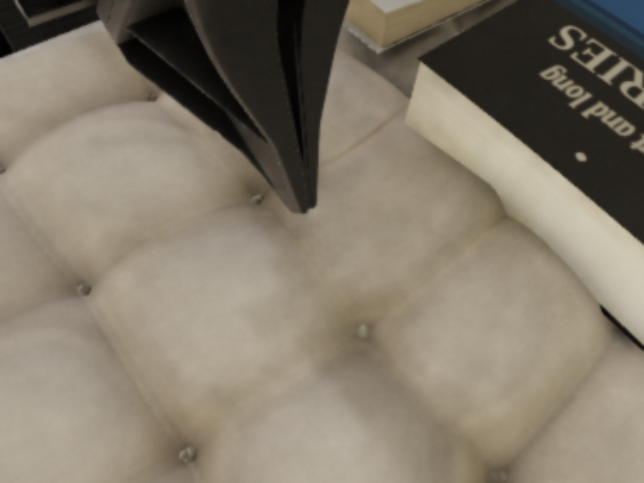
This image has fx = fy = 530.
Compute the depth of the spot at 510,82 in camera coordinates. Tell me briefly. Estimated at 19.7 cm.
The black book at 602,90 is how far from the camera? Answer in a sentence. That's 19.5 cm.
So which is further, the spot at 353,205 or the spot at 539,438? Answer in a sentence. I think the spot at 353,205.
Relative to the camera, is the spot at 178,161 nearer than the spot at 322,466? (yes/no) No.
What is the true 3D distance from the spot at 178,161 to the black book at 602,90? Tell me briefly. Somewhere around 17.8 cm.
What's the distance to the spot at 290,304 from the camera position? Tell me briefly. Maybe 20.4 cm.
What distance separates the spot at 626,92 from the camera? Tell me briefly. Maybe 19.5 cm.
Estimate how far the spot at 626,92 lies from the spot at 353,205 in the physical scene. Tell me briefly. Somewhere around 12.2 cm.
